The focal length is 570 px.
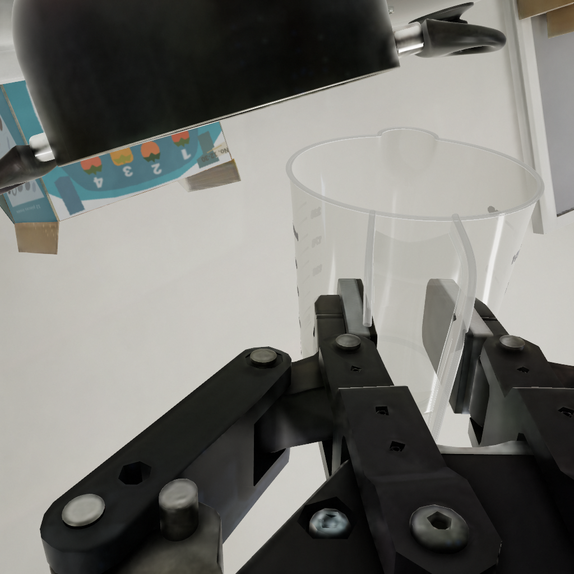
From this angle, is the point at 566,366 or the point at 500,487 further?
the point at 566,366

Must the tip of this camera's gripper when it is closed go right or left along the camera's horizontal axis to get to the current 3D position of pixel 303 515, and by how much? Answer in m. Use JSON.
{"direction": "left", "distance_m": 0.028}

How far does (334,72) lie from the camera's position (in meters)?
0.30

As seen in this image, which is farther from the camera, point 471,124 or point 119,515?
point 471,124

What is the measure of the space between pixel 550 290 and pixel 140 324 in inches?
41.49

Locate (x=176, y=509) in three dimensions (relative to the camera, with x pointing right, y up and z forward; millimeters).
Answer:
(-15, -31, 80)

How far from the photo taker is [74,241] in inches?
41.10

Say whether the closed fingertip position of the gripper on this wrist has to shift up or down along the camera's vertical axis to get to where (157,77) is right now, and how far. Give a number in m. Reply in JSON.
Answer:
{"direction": "up", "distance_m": 0.111}

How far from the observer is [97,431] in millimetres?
1124

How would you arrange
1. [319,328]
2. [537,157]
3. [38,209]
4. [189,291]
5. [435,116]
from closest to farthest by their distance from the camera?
[319,328]
[38,209]
[189,291]
[435,116]
[537,157]

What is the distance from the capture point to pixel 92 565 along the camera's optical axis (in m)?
0.07

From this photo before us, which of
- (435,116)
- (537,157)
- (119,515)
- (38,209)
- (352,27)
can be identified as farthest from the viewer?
(537,157)

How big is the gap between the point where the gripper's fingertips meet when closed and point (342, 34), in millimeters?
198

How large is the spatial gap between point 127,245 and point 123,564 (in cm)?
104.6

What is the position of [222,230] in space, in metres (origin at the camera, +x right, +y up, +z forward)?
(-0.129, 0.114, 1.143)

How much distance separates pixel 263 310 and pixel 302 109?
0.42 m

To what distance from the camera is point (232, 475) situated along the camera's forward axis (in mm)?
102

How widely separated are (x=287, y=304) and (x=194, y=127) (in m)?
0.74

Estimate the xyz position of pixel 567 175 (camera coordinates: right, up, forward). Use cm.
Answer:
(69.5, 27.7, 141.4)

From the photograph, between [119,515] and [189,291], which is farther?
[189,291]

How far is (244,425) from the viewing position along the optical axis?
0.10m

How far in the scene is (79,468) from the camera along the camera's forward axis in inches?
44.24

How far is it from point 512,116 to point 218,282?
80.4cm

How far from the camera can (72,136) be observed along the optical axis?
1.053 ft

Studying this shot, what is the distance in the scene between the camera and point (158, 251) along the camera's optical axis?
1.10 meters

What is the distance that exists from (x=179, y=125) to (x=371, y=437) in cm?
23.9

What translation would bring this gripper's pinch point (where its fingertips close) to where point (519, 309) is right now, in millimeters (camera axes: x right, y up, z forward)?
(572, -50, 1307)
